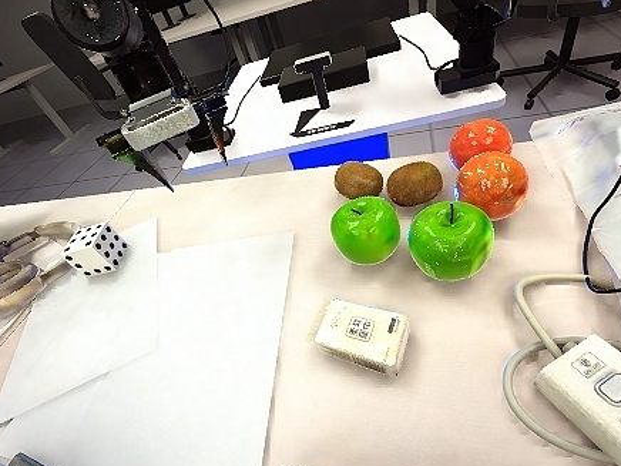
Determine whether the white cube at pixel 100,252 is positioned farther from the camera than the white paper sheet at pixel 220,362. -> Yes.
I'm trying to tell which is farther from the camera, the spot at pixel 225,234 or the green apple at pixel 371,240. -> The spot at pixel 225,234.
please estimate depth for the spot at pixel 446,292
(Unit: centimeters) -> 34.5cm.
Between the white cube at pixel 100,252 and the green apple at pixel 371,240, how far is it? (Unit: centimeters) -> 41.6cm.
